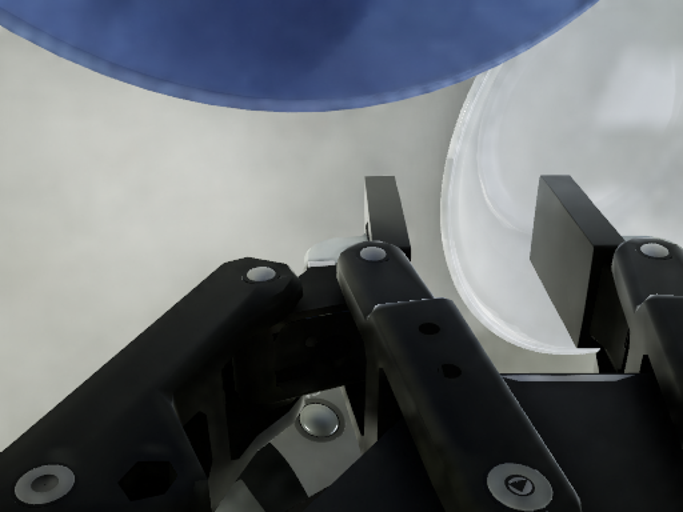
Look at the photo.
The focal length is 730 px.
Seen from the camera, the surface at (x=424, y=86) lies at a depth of 5.1in.
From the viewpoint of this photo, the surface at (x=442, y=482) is 2.9in away.
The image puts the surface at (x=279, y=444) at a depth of 8.4in.
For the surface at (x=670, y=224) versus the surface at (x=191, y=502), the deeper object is the surface at (x=670, y=224).
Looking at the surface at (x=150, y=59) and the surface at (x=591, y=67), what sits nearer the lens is the surface at (x=150, y=59).
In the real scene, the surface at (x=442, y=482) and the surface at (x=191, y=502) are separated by 1.0in, point to point.
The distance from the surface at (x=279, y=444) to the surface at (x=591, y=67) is 5.7in.
